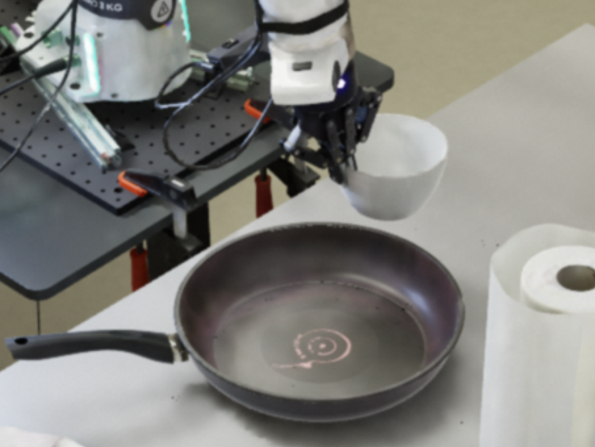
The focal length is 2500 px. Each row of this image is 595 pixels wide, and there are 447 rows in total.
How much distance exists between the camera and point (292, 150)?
262.7cm

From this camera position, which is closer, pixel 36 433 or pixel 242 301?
pixel 36 433

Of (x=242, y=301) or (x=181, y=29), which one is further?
(x=181, y=29)

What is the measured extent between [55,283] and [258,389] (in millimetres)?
306

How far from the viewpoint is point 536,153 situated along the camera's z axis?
3.03 metres

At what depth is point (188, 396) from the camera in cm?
266.3

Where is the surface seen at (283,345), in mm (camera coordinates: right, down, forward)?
(-16, 132, 2726)

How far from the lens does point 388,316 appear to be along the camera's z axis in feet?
9.08

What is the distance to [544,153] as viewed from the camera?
302.8cm

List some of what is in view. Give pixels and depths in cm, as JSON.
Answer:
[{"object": "black frying pan", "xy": [276, 299], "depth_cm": 279.3}, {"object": "white bowl", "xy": [403, 150], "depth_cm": 278.8}, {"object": "white paper towel roll", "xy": [568, 372], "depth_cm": 236.8}]

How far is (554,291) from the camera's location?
2352 millimetres

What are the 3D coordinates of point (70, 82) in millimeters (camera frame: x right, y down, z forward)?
(-269, -167, 2963)

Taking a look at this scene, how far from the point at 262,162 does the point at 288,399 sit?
456 mm

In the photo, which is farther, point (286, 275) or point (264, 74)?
point (264, 74)

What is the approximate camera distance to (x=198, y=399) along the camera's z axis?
2.66 m

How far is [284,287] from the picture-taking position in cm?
281.2

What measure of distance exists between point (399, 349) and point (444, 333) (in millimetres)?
51

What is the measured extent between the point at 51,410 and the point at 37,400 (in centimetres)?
2.4
